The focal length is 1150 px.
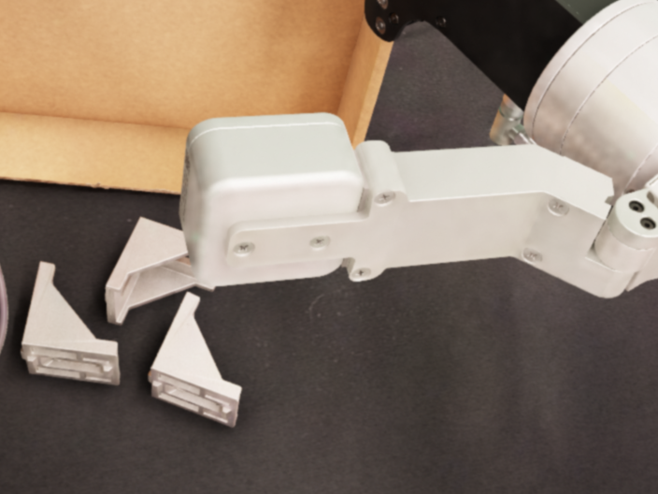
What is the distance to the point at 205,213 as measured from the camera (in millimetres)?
284

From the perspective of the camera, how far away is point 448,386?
545 mm

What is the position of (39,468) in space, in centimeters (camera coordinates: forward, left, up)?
(49.6, 12.4, -9.5)

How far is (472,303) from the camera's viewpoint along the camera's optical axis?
1.868 ft

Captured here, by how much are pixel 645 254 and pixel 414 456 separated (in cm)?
24.1

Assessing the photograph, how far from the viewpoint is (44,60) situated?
547mm

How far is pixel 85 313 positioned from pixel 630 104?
0.970 ft

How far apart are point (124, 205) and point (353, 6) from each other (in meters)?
0.147

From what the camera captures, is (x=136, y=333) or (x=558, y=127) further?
(x=136, y=333)

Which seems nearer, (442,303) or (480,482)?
(480,482)

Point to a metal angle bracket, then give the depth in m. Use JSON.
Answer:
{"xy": [162, 274], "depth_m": 0.546}

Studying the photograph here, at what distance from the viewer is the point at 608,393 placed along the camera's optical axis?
556 millimetres

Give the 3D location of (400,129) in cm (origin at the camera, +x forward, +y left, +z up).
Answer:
(61.5, -3.8, 6.2)

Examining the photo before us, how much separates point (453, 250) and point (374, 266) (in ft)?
0.074

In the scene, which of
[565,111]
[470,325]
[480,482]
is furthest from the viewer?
[470,325]

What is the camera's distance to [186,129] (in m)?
0.589

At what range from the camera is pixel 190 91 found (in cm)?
56.7

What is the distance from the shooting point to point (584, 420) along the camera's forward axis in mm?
547
